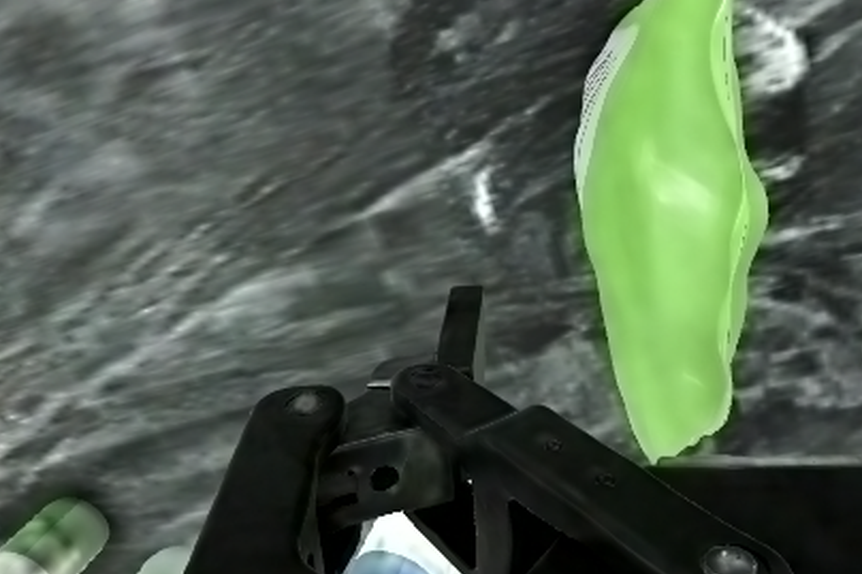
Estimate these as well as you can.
The approach depth from the fingertips to the green snack bag at <675, 254> is about 38 millimetres.
With respect to the fingers, the green snack bag at <675, 254> is located on the right.
Of the point at <715, 342> and the point at <675, 26>, the one closer to the gripper's fingertips is the point at <715, 342>.
